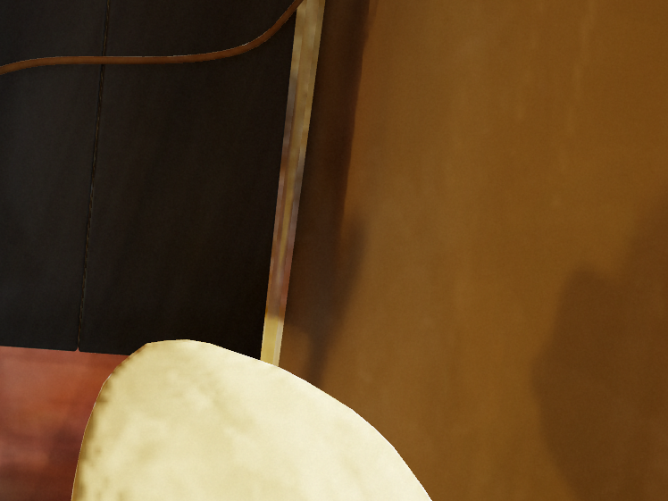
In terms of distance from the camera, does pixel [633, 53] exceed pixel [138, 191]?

No

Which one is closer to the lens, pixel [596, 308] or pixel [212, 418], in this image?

Pixel [212, 418]

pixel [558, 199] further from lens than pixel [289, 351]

No

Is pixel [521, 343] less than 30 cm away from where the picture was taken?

No

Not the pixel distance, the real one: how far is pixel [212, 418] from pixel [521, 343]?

Roughly 33.5 cm

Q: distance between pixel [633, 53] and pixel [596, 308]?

Roughly 13.0 cm

